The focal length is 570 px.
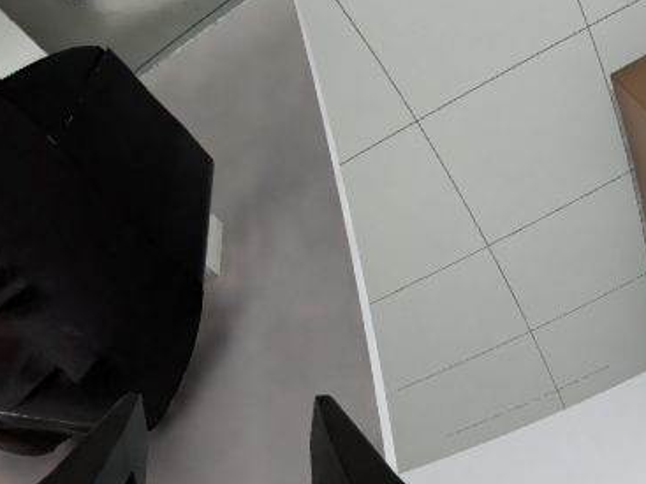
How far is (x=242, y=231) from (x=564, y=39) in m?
0.982

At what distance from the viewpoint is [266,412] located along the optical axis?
0.325 m

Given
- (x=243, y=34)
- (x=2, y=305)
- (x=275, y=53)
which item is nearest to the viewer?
(x=2, y=305)

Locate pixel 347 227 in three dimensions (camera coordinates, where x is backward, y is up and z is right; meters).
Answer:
(-0.401, 0.010, 0.017)

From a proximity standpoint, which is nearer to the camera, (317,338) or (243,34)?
(317,338)

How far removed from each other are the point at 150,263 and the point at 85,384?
89 millimetres

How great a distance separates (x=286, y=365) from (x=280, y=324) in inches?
1.36

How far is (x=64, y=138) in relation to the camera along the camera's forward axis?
29.6cm

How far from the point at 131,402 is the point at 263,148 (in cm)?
46.5

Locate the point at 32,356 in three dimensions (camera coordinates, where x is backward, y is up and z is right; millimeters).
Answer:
(-306, -69, -175)

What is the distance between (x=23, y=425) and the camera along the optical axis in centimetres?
35.0

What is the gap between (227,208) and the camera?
0.506 meters

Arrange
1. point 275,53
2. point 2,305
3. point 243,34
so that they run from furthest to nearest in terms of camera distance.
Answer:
point 243,34 → point 275,53 → point 2,305

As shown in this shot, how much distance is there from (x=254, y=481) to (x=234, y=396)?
66mm

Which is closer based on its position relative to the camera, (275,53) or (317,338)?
(317,338)

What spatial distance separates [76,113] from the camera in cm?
31.8

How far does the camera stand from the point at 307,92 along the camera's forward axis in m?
0.571

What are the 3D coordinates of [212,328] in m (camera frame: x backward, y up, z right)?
(-0.406, -0.063, -0.081)

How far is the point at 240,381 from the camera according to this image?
354 millimetres

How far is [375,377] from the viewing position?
0.305 m

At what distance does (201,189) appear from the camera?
0.428 m

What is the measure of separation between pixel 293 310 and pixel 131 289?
0.351ft
